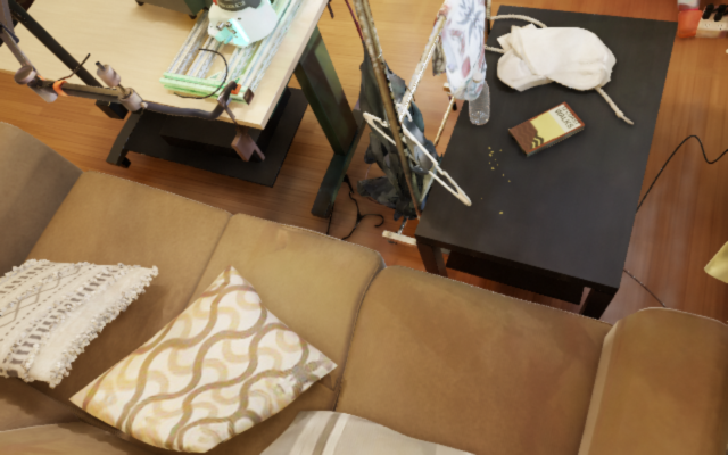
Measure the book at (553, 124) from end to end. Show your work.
True span ~ 19.2 cm
Edge pixels: (516, 144), (575, 114)
Span in the image = sqrt((575 - 516)**2 + (144 - 114)**2) = 66 px
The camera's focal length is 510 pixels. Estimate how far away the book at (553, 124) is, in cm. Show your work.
Depth = focal length * true span / span in the image = 510 * 19.2 / 66 = 148.4 cm
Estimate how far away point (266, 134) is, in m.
2.143
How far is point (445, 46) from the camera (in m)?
1.317
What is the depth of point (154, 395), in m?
1.264
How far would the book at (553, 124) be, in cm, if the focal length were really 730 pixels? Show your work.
Depth = focal length * true span / span in the image = 730 * 19.2 / 66 = 212.4 cm
